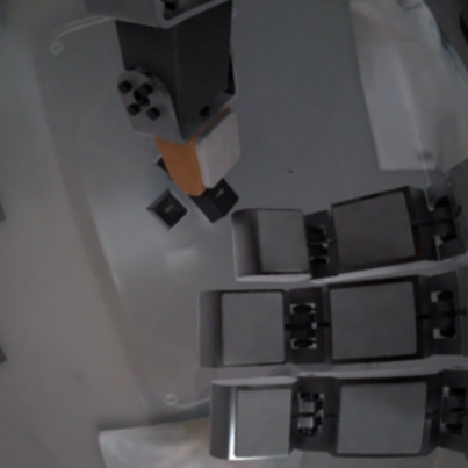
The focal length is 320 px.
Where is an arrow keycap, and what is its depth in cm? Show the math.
Position in the image: (162, 207)
Endpoints: (156, 198), (179, 221)
Size in the image = √((179 - 156)² + (221 - 198)²) = 33 px
Actual size ≈ 1.8 cm
Depth = focal length · actual size / size in the image = 320 · 1.8 / 33 = 17.5 cm
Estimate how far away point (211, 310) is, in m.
0.12
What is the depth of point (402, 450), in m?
0.08
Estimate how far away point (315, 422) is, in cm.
10.9
